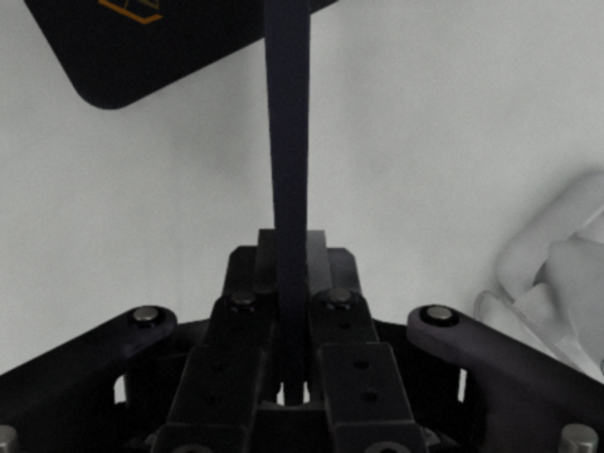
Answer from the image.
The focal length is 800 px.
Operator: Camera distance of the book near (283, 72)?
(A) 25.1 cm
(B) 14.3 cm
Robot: (B) 14.3 cm
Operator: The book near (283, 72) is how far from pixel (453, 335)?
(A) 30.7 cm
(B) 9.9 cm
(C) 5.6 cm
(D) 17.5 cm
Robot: (C) 5.6 cm
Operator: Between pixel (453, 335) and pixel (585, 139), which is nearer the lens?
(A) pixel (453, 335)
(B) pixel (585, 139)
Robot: (A) pixel (453, 335)
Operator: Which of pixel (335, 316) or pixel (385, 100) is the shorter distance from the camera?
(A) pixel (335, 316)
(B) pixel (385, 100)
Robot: (A) pixel (335, 316)
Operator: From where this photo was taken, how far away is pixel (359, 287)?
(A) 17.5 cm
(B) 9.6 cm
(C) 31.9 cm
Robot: (A) 17.5 cm
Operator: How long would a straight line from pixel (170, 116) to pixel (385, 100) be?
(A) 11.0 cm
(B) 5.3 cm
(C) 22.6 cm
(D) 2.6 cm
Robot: (A) 11.0 cm
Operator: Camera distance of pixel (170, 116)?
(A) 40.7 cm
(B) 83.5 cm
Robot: (A) 40.7 cm
